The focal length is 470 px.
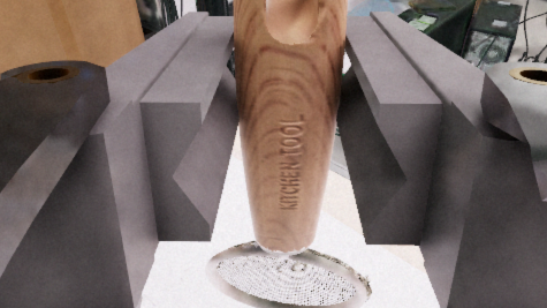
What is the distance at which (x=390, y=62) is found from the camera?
2.82 inches

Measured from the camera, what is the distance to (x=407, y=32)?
0.086 metres

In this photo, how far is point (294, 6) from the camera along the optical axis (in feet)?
0.288

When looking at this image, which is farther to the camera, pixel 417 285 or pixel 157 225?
pixel 417 285

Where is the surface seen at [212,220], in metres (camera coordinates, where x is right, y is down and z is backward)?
(-0.009, 0.010, -0.068)

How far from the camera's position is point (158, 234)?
6.6 cm

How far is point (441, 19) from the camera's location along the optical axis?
1.710m

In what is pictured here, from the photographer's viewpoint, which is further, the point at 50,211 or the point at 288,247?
the point at 288,247

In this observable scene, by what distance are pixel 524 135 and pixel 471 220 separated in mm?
15

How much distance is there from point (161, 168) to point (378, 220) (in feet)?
0.098

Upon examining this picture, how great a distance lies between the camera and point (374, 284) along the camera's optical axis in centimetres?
59.1

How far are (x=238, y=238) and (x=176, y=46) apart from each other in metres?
0.589

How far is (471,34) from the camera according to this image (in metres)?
1.694

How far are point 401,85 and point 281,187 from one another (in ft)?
0.201

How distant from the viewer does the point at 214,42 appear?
0.084 metres

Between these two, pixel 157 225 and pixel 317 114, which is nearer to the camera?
pixel 157 225

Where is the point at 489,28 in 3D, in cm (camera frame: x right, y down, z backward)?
(77.7, -45.1, -167.6)
